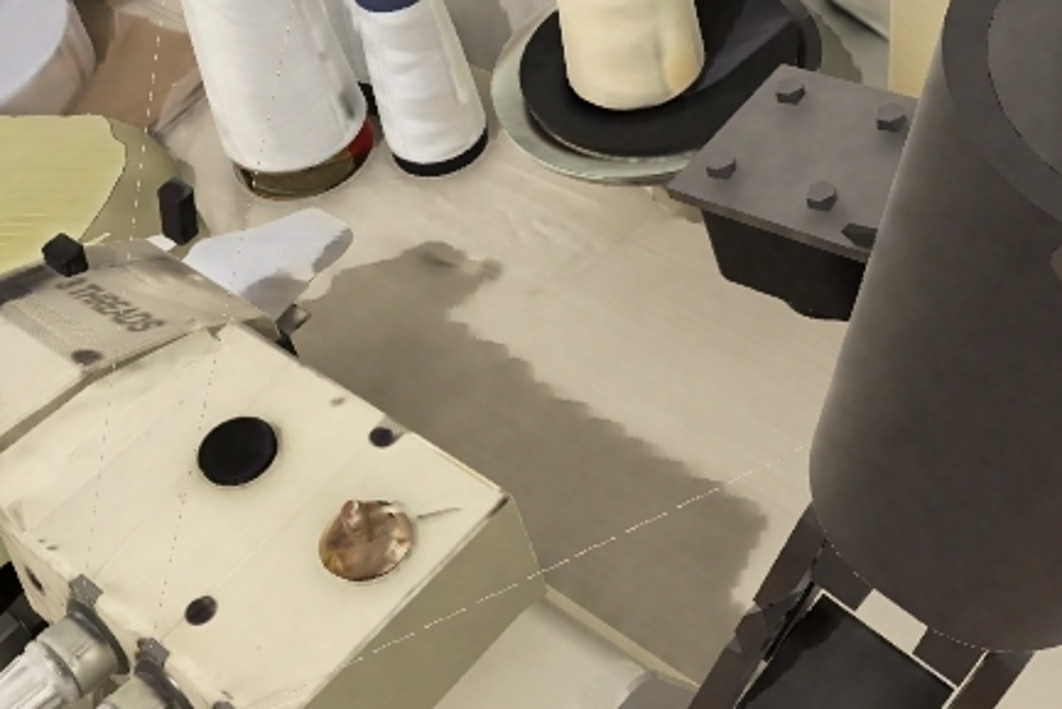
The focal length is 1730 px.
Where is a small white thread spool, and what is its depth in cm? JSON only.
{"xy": [425, 118], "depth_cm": 81.6}
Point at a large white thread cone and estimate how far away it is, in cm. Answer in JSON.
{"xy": [236, 6], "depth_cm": 77.5}
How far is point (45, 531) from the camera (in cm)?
49.4
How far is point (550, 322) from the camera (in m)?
0.760
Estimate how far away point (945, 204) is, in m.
0.143
